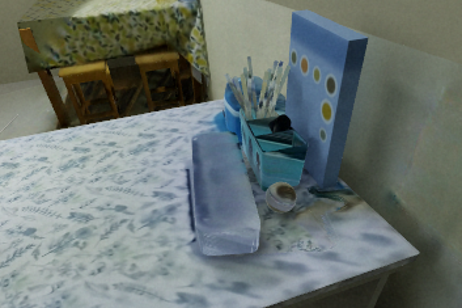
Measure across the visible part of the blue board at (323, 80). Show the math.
True size ≈ 31.4 cm
Edges: (314, 180), (330, 19)
Size in pixels = √((330 - 314)² + (180 - 19)²) = 162 px
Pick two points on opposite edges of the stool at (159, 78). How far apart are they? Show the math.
True size ≈ 37.1 cm
Edges: (156, 52), (163, 104)
Size in pixels = √((163 - 156)² + (104 - 52)²) = 52 px
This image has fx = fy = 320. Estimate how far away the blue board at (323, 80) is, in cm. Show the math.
Depth = focal length × true size / size in pixels = 320 × 31.4 / 162 = 62.0 cm
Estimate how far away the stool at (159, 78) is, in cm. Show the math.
Depth = focal length × true size / size in pixels = 320 × 37.1 / 52 = 228.3 cm
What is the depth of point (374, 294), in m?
0.596
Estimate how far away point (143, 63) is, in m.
2.182
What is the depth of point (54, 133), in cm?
90.6
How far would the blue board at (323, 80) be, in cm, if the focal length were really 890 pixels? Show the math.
Depth = focal length × true size / size in pixels = 890 × 31.4 / 162 = 172.5 cm
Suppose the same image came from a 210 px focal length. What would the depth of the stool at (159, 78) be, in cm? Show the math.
Depth = focal length × true size / size in pixels = 210 × 37.1 / 52 = 149.8 cm
